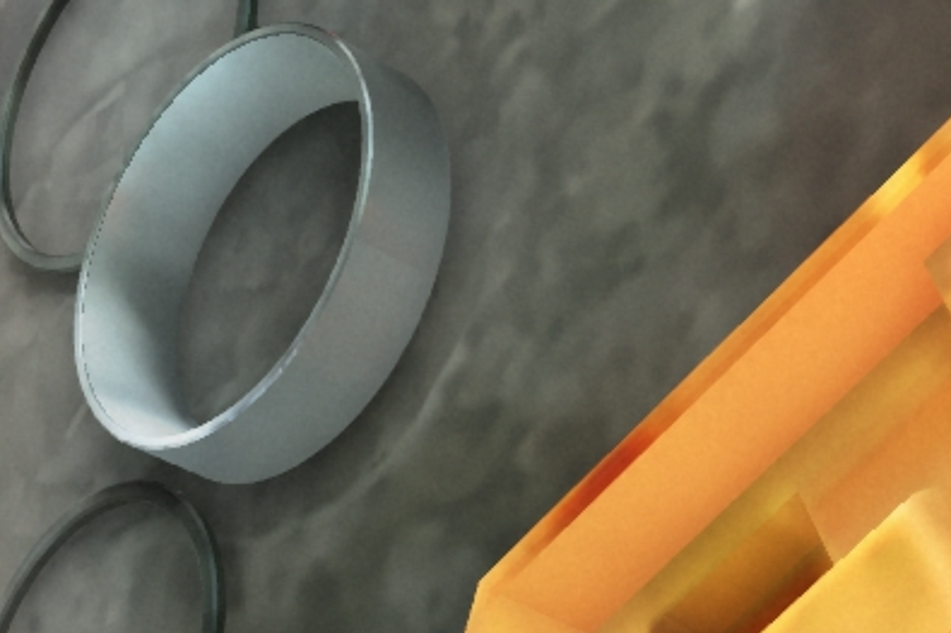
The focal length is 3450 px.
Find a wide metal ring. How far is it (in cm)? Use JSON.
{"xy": [222, 138], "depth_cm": 64.0}
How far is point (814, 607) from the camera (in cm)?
47.2
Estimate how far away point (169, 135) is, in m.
0.639
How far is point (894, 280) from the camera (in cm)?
47.3
